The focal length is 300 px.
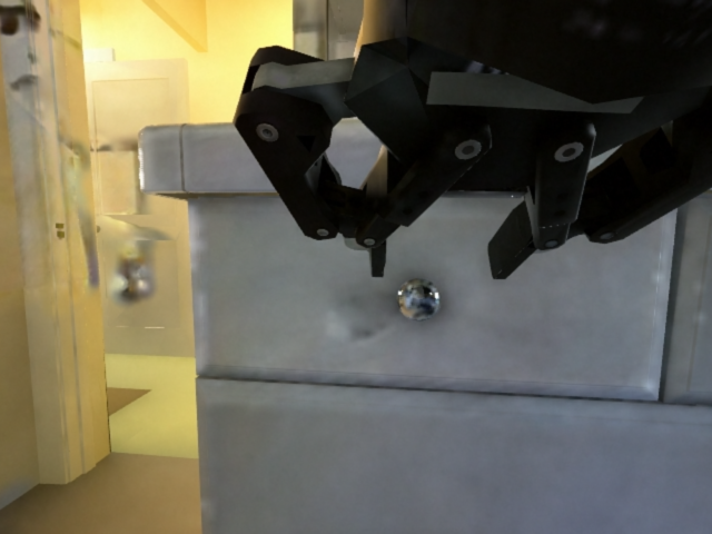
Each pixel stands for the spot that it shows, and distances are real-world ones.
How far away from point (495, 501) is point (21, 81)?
4.955ft

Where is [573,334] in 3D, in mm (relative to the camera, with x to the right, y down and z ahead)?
(164, 51, 215)

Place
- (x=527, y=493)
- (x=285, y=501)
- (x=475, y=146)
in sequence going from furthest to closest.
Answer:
(x=285, y=501), (x=527, y=493), (x=475, y=146)

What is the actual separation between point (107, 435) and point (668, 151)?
166.5cm

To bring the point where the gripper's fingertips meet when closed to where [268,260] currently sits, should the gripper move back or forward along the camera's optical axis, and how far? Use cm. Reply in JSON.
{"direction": "forward", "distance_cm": 7.6}

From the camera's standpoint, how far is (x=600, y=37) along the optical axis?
33mm

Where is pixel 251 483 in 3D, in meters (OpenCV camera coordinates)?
(-0.089, 0.187, 0.264)

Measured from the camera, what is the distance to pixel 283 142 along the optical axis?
0.08m

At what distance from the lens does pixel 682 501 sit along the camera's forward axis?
0.696 ft

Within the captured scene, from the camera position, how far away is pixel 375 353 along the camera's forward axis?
0.24m

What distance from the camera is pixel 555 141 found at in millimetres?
68

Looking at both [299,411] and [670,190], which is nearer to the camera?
[670,190]

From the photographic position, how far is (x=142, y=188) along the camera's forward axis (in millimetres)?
245

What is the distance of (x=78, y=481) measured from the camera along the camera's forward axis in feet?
3.53

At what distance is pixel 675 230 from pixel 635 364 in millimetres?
103

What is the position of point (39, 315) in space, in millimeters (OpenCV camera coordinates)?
(-1007, 155, 1015)

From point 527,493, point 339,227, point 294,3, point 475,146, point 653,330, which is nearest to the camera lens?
point 475,146

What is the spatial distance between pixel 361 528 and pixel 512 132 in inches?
12.35

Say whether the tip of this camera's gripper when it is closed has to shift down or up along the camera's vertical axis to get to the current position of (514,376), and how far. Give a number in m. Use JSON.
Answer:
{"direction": "down", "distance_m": 0.086}

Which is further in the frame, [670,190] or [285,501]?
[285,501]

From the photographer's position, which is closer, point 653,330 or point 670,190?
point 670,190

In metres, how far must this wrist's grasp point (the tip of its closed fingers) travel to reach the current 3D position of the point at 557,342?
0.13

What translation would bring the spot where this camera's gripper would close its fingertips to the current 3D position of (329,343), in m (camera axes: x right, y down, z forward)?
(-0.066, 0.063, 0.075)

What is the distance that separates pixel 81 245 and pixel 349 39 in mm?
1109

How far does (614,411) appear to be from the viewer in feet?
0.71

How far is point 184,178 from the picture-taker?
0.780 feet

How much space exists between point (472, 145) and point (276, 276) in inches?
7.96
